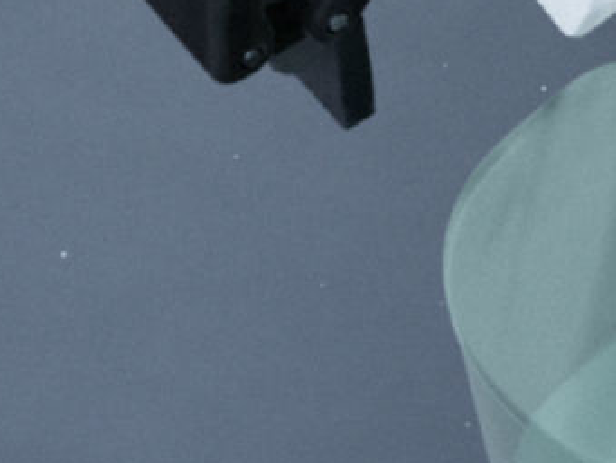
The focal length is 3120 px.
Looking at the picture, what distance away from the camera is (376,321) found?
89.6 centimetres

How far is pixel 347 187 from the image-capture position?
918mm

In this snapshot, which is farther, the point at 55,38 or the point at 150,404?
the point at 55,38

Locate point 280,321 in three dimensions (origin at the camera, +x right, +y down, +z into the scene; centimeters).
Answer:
(-0.8, 2.6, 89.9)

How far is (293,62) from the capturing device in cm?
59.4

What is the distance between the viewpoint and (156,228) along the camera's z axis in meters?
0.919

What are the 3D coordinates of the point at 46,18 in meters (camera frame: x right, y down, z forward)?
(-0.080, -0.065, 0.959)

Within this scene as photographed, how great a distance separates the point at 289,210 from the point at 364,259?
28mm

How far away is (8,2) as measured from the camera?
0.964m

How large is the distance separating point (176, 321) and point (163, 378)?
0.019 meters

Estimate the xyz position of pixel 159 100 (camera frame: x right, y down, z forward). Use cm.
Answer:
(-4.5, -3.9, 94.0)

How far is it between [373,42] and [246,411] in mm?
127

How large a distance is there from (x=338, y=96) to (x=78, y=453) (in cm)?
29.7

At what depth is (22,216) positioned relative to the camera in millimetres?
926

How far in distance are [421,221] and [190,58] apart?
9.2cm

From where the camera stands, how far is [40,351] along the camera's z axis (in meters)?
0.903

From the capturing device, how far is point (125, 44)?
0.951 m

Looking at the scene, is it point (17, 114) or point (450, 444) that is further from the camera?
point (17, 114)

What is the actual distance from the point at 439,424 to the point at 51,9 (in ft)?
0.615

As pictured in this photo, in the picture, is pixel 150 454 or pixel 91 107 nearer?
pixel 150 454

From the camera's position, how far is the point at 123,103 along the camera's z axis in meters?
0.941
